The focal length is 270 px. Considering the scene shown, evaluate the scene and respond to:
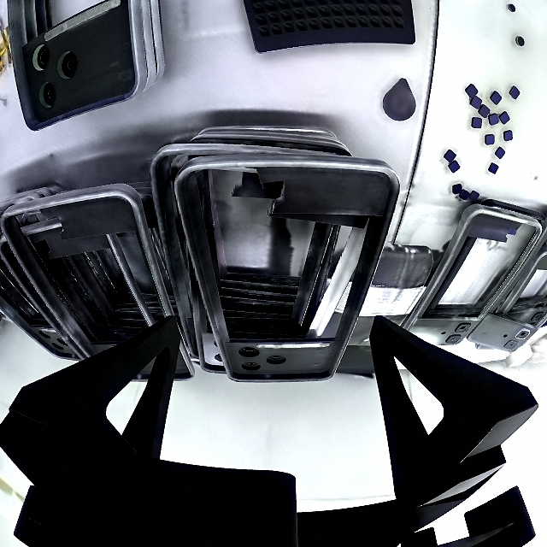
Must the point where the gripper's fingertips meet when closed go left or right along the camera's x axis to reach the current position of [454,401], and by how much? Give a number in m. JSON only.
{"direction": "right", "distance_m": 0.047}

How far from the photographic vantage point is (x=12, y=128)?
0.126 metres

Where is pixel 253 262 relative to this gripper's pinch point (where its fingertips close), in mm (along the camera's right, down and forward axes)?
(-17, -33, 100)

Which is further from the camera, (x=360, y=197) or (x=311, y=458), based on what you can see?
(x=311, y=458)

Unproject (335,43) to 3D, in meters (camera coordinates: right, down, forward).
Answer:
(0.030, -0.111, 0.096)

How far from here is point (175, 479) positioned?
0.115 feet

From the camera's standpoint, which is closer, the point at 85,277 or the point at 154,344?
the point at 154,344

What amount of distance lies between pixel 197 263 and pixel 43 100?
13.2 centimetres

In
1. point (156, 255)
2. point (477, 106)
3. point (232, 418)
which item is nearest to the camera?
point (477, 106)

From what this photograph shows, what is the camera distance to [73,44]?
0.229ft

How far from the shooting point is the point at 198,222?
108 mm

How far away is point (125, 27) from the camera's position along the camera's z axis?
0.069m

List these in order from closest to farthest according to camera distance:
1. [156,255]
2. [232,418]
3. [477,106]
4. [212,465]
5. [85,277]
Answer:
[477,106]
[85,277]
[156,255]
[212,465]
[232,418]

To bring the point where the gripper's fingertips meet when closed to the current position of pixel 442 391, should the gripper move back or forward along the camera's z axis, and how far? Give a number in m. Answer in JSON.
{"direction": "back", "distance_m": 0.058}

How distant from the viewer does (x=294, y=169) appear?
90 millimetres

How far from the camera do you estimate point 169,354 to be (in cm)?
10.6

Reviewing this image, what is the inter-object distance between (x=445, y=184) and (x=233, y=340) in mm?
177

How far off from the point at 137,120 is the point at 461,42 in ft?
0.641

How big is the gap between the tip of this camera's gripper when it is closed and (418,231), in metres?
0.135

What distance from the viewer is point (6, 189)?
0.552 ft

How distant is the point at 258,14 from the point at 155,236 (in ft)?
0.494

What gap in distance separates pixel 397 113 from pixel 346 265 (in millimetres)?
91

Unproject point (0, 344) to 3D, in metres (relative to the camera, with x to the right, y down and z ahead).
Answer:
(-0.605, 0.156, 0.371)

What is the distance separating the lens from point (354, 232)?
12.5 cm

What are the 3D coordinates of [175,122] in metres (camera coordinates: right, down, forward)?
(-0.058, -0.090, 0.138)

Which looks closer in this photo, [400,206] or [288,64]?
[288,64]

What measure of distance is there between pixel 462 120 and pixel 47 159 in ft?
0.969
